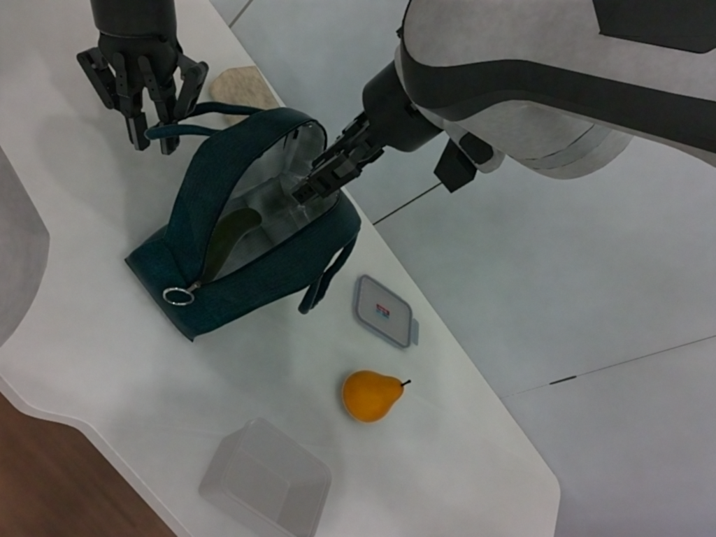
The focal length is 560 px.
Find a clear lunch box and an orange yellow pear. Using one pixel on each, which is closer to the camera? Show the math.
Clear lunch box: pixel (237, 484), depth ~ 60.1 cm
Orange yellow pear: pixel (365, 401), depth ~ 72.5 cm
Compare the depths: 60.1 < 72.5
Answer: clear lunch box
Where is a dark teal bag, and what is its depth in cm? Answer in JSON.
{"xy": [264, 277], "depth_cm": 53.6}
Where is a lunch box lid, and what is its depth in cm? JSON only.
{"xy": [384, 306], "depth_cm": 89.6}
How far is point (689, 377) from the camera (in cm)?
86.7
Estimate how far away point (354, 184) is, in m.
0.951
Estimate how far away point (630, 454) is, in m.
0.985
